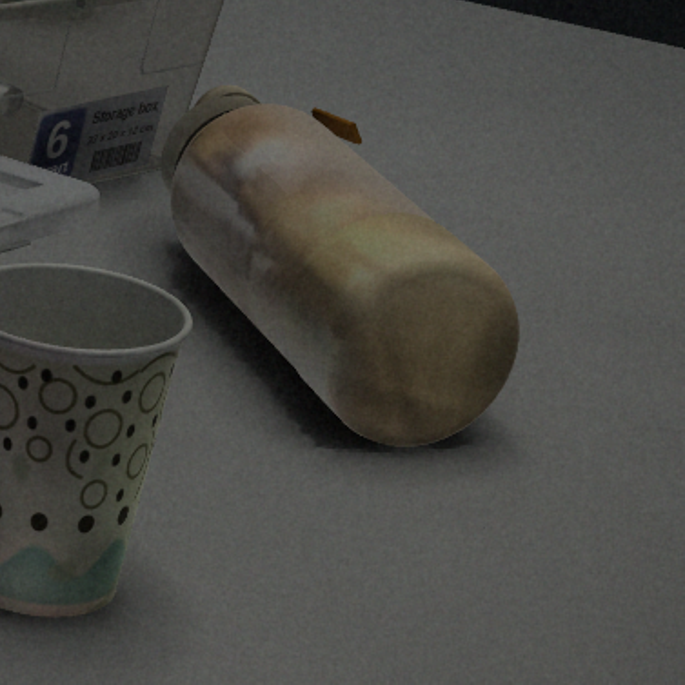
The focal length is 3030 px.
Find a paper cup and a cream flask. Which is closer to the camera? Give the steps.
Paper cup: pixel (49, 331), depth ≈ 115.0 cm
Cream flask: pixel (338, 306), depth ≈ 127.7 cm
Compare the depths: 115.0 < 127.7
Closer: paper cup
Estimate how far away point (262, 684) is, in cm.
109.3
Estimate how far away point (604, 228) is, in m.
1.621
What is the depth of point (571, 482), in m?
1.297
